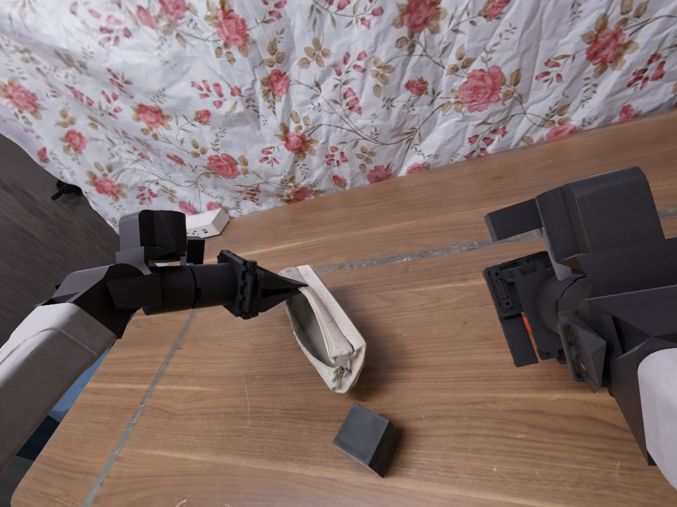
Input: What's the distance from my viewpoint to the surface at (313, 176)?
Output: 855 millimetres
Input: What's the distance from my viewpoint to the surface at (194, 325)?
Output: 756 millimetres
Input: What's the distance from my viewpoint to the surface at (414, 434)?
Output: 428 millimetres
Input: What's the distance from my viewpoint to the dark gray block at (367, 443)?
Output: 392 millimetres
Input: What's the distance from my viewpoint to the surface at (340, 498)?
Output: 413 millimetres
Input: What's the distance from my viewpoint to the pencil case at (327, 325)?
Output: 446 millimetres
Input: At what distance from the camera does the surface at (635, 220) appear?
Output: 191 millimetres
